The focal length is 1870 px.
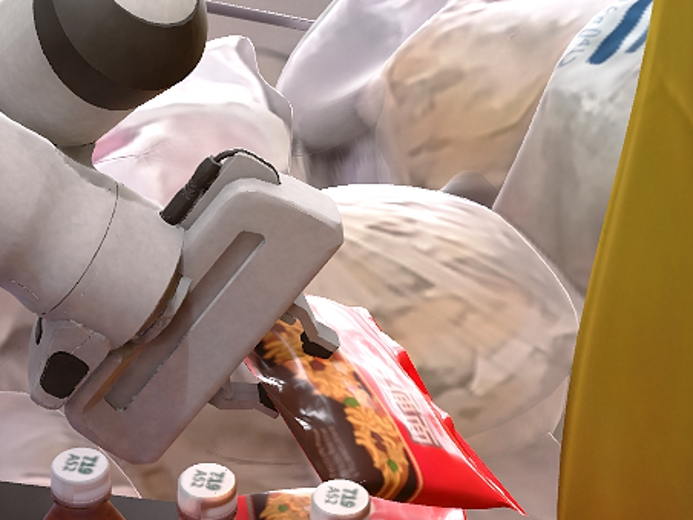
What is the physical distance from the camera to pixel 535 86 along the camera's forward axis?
2.466 m

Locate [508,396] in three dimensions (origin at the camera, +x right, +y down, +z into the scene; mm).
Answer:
(176, 149, 2040)

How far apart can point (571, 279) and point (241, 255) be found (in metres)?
1.239

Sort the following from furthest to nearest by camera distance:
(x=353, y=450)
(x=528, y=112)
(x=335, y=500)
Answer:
(x=528, y=112), (x=353, y=450), (x=335, y=500)

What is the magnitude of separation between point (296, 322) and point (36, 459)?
95.6 centimetres

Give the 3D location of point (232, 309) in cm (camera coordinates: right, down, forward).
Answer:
(-6.5, 2.8, 106.3)

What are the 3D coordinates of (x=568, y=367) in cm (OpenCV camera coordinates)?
(24.5, 11.9, 207.5)

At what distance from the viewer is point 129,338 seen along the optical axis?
103.6cm

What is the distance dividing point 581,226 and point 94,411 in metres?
1.229

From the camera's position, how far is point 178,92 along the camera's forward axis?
2.369 m

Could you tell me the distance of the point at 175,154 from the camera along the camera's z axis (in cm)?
232.9

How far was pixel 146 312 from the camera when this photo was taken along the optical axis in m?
1.027

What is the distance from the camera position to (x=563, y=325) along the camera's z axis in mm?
2114

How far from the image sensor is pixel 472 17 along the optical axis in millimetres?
2522

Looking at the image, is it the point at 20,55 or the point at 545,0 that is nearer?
the point at 20,55

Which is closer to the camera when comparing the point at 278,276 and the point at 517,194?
the point at 278,276

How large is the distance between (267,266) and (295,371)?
0.242 ft

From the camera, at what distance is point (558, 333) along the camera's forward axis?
2.104 metres

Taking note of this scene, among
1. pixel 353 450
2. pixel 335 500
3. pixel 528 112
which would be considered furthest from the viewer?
pixel 528 112

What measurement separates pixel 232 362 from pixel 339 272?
965 millimetres

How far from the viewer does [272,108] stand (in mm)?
2466

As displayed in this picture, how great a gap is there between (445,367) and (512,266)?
6.88 inches

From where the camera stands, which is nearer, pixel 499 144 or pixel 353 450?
pixel 353 450
